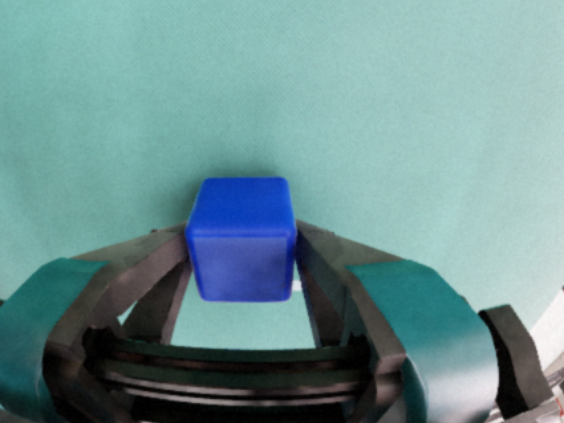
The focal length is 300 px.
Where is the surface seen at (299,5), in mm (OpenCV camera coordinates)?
(8, -79, 96)

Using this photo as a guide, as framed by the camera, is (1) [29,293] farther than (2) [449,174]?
No

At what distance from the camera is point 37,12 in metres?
0.081

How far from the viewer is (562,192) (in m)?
0.152

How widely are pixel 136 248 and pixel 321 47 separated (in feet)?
0.331

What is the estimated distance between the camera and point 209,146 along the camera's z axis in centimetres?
12.6

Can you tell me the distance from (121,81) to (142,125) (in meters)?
0.022

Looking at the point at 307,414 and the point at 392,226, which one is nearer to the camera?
the point at 307,414

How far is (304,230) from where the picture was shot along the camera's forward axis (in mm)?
113

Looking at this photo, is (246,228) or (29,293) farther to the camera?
(246,228)

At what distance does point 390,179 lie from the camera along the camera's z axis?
0.456ft

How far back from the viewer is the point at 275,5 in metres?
0.096

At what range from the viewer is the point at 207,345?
0.678ft

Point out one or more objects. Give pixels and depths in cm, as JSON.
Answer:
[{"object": "blue block", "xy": [230, 241], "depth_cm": 10.0}]

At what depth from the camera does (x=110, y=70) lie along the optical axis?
10.3 cm

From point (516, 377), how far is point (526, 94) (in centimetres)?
14.6

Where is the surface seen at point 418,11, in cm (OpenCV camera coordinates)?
(5.9, -8.3, 9.7)

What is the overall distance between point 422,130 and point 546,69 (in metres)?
0.094
